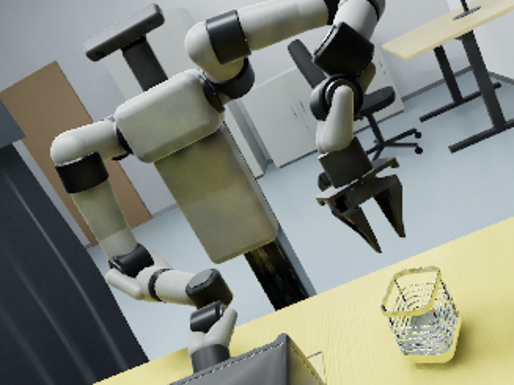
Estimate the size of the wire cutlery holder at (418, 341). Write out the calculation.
True span ≈ 14.5 cm
Edge pixels: (401, 270), (443, 362)
Apparent span = √((443 - 401)² + (362 - 270)²) = 101 px
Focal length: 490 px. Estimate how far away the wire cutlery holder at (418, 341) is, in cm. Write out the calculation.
Distance from the camera = focal length · true span / apparent span = 490 · 14.5 / 101 = 70.3 cm
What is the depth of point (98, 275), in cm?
228.3
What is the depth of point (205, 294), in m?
0.778
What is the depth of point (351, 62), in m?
0.596
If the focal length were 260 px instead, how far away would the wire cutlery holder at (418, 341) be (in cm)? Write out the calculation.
Distance from the camera = focal length · true span / apparent span = 260 · 14.5 / 101 = 37.3 cm
